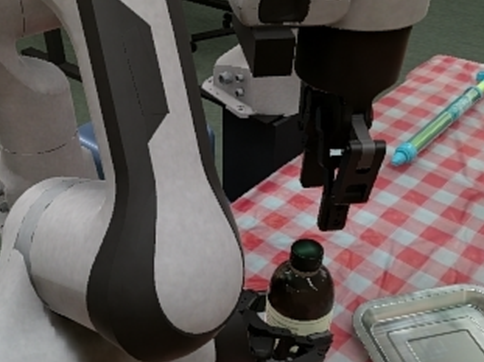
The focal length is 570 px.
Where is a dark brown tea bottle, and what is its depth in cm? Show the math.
Location: (308, 308)
Opposite edges: (267, 294), (334, 303)
Size in pixels = √((334 - 267)² + (303 - 294)²) = 68 px
Real size ≈ 6.1 cm
Distance = focal length · real size / size in pixels = 570 · 6.1 / 68 = 51.1 cm
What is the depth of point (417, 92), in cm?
112.0
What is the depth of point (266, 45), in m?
0.354
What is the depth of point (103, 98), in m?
0.285
